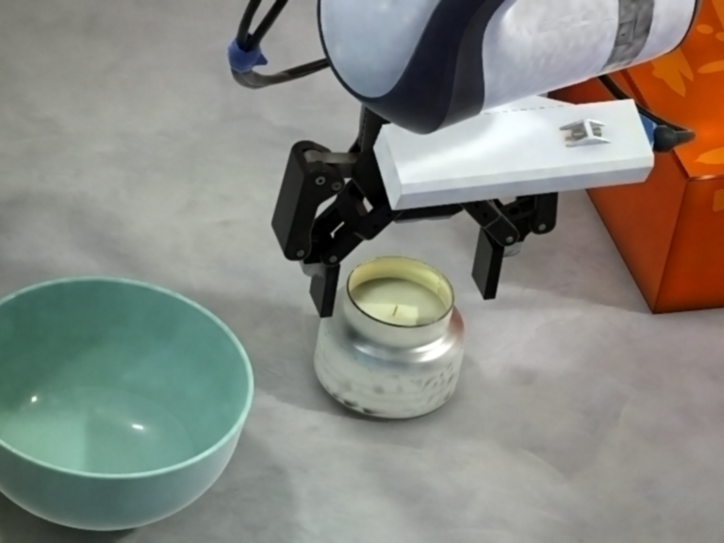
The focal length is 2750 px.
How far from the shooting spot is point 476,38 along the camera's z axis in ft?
3.845

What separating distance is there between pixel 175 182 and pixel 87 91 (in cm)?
9.9

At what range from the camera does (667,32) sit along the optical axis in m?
1.249

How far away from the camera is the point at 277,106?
1702 millimetres

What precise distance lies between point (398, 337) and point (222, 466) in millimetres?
139

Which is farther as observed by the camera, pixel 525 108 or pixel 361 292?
pixel 361 292

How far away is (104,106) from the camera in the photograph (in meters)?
1.679

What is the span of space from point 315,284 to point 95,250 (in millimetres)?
166

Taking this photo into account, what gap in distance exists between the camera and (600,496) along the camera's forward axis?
1.472 metres

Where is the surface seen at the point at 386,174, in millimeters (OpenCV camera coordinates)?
(12, -46, 1315)

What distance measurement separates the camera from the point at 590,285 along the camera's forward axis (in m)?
1.609

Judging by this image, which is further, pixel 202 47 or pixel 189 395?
pixel 202 47

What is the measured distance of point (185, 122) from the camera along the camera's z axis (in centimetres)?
167.8

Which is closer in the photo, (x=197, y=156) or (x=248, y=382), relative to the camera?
(x=248, y=382)

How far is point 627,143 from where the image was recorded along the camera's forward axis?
133.8cm

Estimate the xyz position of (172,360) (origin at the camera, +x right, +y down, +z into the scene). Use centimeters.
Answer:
(-10.0, 4.7, 145.5)

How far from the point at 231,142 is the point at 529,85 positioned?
0.472 m
